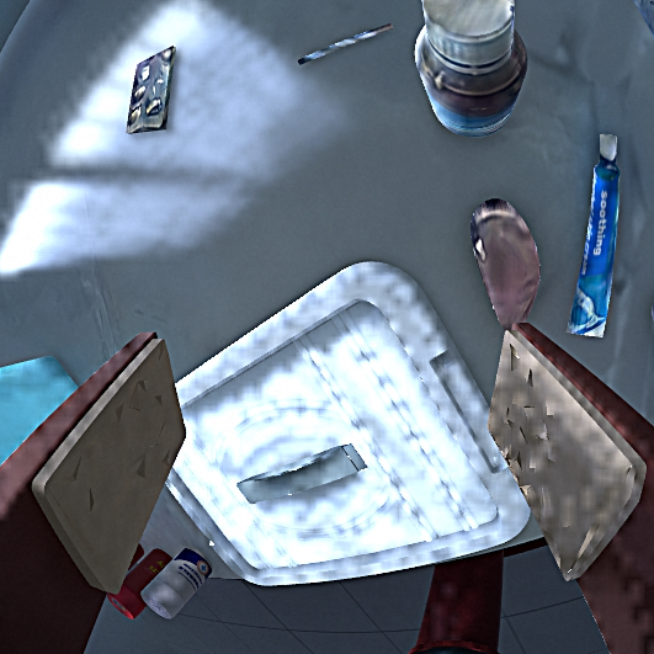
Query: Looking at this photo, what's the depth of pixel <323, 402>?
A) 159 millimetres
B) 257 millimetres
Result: B
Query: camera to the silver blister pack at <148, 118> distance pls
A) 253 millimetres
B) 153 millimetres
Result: A
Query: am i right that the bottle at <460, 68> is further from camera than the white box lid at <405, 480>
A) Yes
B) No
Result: B
